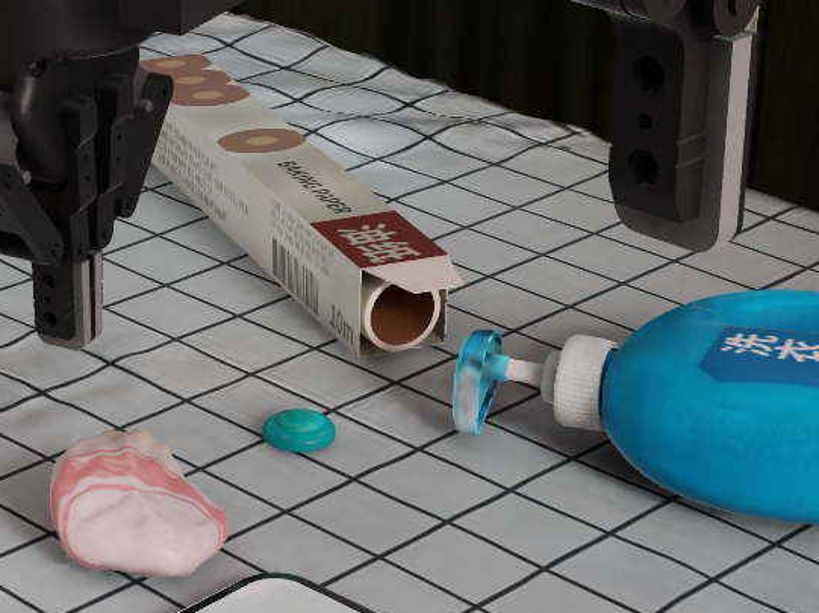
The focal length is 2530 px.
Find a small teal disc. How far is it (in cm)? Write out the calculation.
Pixel: (308, 426)
Edges: (261, 430), (336, 430)
Span in the image = 336 - 261 = 75 px
Physical span ~ 3.0 cm
Distance = focal length * physical span / span in the image = 2530 * 3.0 / 75 = 101.2 cm
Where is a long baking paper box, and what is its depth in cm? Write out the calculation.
Pixel: (326, 244)
Edges: (249, 254), (328, 157)
Span in the image = sqrt((328 - 249)**2 + (254 - 157)**2) = 125 px
Physical span ~ 5.8 cm
Distance = focal length * physical span / span in the image = 2530 * 5.8 / 125 = 117.4 cm
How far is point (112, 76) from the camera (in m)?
0.948
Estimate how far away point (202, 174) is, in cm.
122.9
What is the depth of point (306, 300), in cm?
112.8
